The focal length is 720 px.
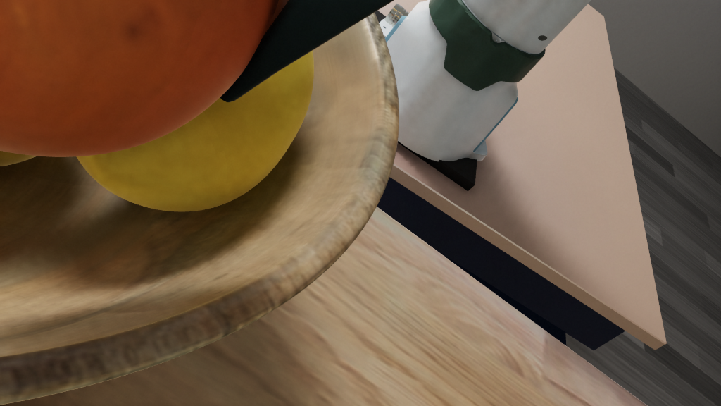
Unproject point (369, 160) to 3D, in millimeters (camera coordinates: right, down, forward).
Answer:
(3, -12, 208)

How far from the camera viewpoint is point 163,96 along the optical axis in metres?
0.119

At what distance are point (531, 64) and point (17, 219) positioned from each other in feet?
1.782

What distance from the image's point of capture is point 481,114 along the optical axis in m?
0.716

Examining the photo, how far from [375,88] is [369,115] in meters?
0.014

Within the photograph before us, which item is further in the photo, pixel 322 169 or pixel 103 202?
pixel 103 202

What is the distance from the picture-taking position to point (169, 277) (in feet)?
0.606

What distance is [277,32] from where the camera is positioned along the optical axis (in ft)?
0.427

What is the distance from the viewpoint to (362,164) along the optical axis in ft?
0.681

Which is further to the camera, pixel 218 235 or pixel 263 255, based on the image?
pixel 218 235

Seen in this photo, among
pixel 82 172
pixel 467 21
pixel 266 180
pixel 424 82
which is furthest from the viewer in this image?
pixel 424 82

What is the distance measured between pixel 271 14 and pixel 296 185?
0.091 metres

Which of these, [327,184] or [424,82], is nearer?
[327,184]

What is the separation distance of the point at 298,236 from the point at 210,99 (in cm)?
5.5

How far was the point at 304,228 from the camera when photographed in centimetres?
18.4

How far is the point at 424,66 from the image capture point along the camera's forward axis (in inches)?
27.01

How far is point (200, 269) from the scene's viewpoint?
0.602 feet

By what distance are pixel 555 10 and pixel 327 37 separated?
1.795 feet

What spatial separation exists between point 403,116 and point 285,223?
524 mm

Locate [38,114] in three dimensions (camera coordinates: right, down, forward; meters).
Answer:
(-0.050, -0.014, 0.112)

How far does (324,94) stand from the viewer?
25.2 centimetres

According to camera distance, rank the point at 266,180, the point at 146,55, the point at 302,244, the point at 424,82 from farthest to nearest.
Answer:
the point at 424,82 → the point at 266,180 → the point at 302,244 → the point at 146,55

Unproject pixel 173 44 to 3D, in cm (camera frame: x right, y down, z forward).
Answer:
(-2.9, -2.4, 11.1)
